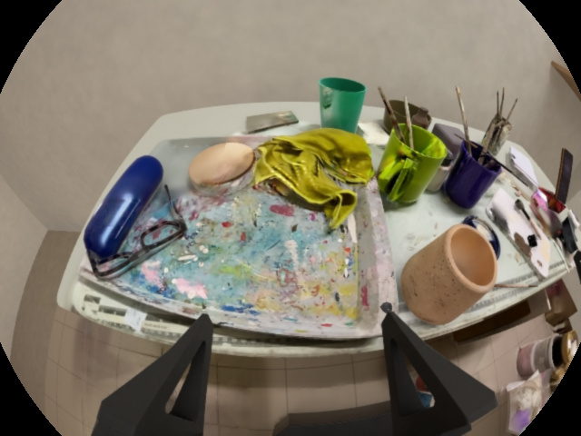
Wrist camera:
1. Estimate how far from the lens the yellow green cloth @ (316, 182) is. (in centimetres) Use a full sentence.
The yellow green cloth @ (316, 182) has a depth from the camera of 27.8 centimeters.
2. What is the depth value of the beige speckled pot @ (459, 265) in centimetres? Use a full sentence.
Along the camera's viewing axis, the beige speckled pot @ (459, 265) is 21.3 centimeters out.
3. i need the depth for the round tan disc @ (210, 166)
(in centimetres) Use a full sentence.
The estimated depth of the round tan disc @ (210, 166) from the camera is 30.9 centimeters.
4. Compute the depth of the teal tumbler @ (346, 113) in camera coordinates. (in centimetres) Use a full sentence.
Seen from the camera, the teal tumbler @ (346, 113) lies at a depth of 33.7 centimeters.
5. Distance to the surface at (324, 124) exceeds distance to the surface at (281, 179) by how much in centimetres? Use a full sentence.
The range offset of the surface at (324, 124) beyond the surface at (281, 179) is 9.2 centimeters.
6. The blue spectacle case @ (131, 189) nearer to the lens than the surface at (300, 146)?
Yes.
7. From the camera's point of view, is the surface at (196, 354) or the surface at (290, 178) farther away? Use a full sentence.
Depth comparison of the surface at (290, 178) and the surface at (196, 354): the farther is the surface at (290, 178).
